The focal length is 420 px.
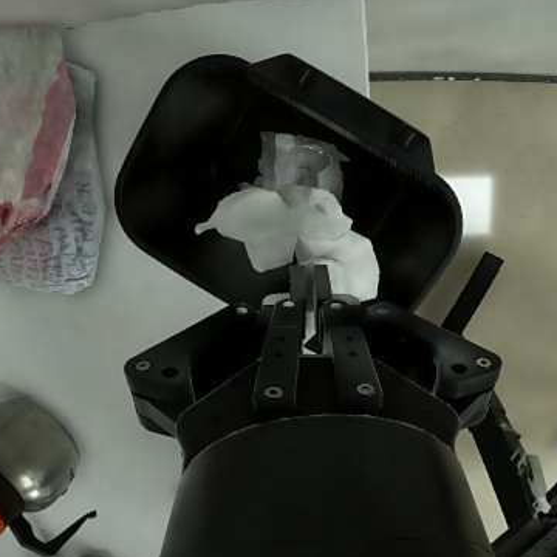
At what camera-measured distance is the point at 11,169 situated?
312mm

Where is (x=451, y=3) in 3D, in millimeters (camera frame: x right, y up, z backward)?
(204, 313, -389)

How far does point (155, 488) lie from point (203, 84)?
56.6cm

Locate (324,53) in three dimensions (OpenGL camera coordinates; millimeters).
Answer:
(40, 200, -338)

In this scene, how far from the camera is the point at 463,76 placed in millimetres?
1046

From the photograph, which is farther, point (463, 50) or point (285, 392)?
point (463, 50)

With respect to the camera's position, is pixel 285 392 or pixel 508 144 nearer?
pixel 285 392

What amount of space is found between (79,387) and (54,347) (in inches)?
2.48

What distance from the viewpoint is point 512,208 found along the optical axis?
1185mm

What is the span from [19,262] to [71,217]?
0.093 m

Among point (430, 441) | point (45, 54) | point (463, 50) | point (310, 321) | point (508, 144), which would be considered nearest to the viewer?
point (430, 441)

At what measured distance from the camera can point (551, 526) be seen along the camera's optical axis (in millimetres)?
497

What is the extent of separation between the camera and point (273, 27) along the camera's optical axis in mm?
334

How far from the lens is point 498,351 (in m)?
1.373

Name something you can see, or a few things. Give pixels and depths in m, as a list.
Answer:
- steel coffee pot (6, 468): 0.442 m

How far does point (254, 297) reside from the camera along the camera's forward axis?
264mm

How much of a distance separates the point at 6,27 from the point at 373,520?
463mm

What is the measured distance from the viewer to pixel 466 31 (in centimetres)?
52.0
